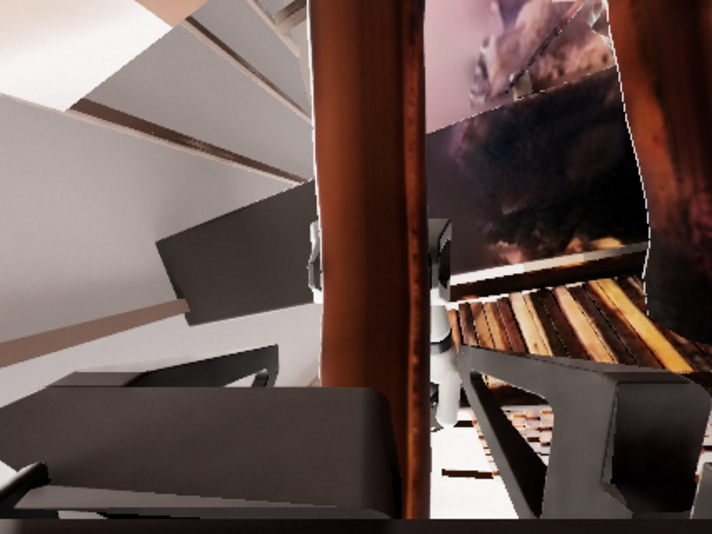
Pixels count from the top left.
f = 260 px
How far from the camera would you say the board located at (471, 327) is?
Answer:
90.2 centimetres.
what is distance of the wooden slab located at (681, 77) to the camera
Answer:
16.3 centimetres.
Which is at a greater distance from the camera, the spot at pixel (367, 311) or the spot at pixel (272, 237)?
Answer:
The spot at pixel (272, 237).
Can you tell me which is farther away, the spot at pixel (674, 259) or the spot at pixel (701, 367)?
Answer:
The spot at pixel (701, 367).
